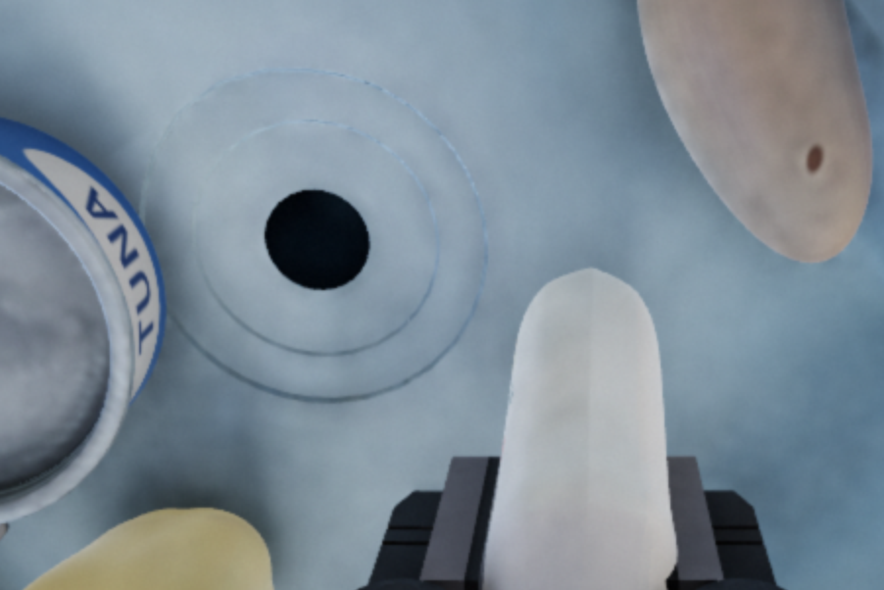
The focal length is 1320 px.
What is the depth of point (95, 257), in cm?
20.0
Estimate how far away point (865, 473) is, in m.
0.229
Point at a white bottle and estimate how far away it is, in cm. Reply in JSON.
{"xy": [557, 565], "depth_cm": 14.2}
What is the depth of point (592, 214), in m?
0.225
